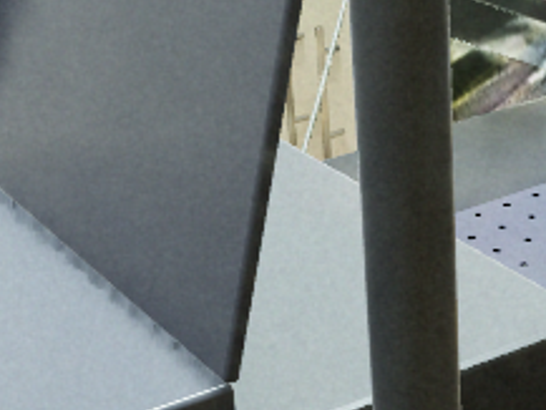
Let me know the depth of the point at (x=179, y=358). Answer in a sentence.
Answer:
Measured from the camera, the point at (x=179, y=358) is 65.0 centimeters away.
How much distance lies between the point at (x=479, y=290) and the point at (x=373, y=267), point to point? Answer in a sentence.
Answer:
From the point at (x=479, y=290) to the point at (x=373, y=267) it is 21.5 centimeters.
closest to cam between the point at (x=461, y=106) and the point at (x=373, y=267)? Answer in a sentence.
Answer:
Between the point at (x=461, y=106) and the point at (x=373, y=267), the one closer to the camera is the point at (x=373, y=267).
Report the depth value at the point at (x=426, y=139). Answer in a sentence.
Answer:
From the lens, the point at (x=426, y=139) is about 49.9 centimeters away.
